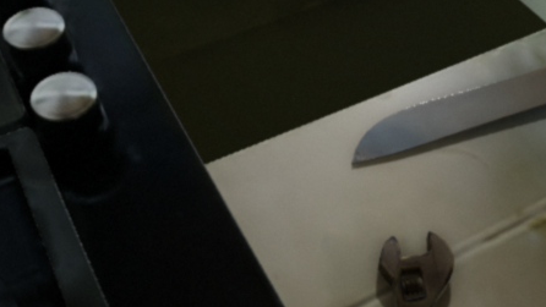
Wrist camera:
How far are the spot at [203, 289] and the knife at pixel [380, 138] from each other? -> I get 18.9 centimeters.
How far are the spot at [186, 175] and the spot at [7, 253] from each other? -> I get 10.7 centimeters.
How far are the spot at [220, 281] and the spot at [195, 191] from each other? -> I get 6.2 centimeters.
How far are the spot at [29, 43] and the spot at [75, 26] from each other? -> I get 6.2 centimeters.
Depth of the spot at [186, 175] from the viewer? -> Roughly 41.1 centimeters.
How far from the camera would you say the knife at pixel [380, 138] is? -> It's about 49.2 centimeters away.
